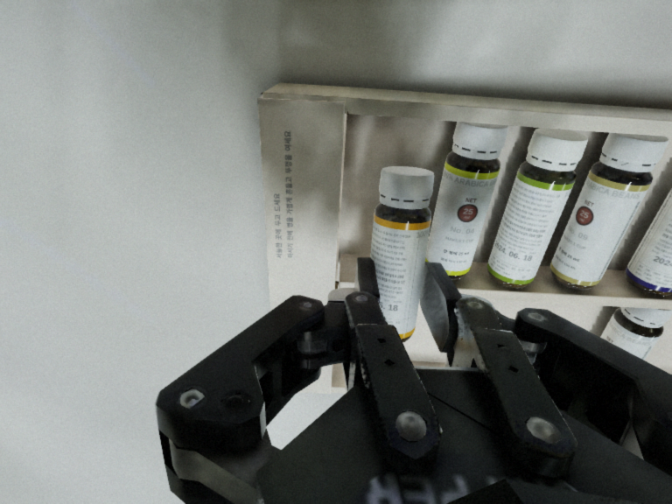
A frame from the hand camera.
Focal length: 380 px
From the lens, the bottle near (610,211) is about 17.1 centimeters away.
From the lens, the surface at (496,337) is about 10.3 centimeters away.
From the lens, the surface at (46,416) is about 31.8 centimeters away.
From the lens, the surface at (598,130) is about 15.2 centimeters away.
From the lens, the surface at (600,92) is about 16.9 centimeters away.
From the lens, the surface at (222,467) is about 7.7 centimeters away.
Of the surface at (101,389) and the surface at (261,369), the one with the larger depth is the surface at (101,389).
